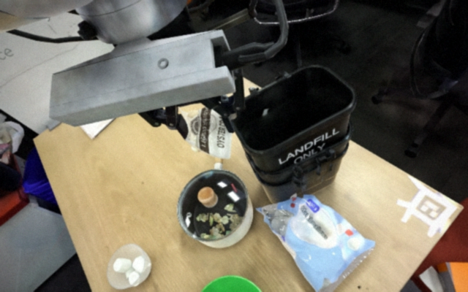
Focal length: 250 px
nearest pick (the clear plastic bowl at (118, 278), the blue patterned bag at (327, 254)) = blue patterned bag
the glass lid at (210, 215) physical width (inches) = 6.6
closest between the landfill bin at (311, 122) and the snack bag at (206, 137) = snack bag
